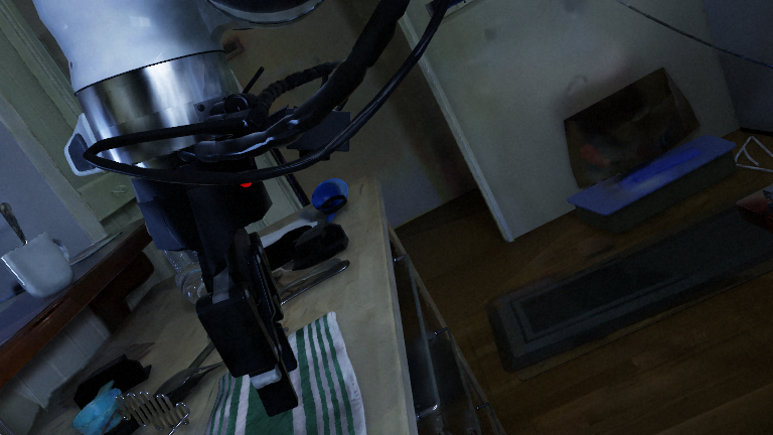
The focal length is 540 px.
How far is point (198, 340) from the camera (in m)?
0.87
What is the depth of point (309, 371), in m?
0.60
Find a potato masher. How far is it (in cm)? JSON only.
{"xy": [162, 395], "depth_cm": 61.7}
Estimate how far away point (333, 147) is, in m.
0.26
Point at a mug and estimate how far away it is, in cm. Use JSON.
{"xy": [41, 266], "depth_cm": 93.3}
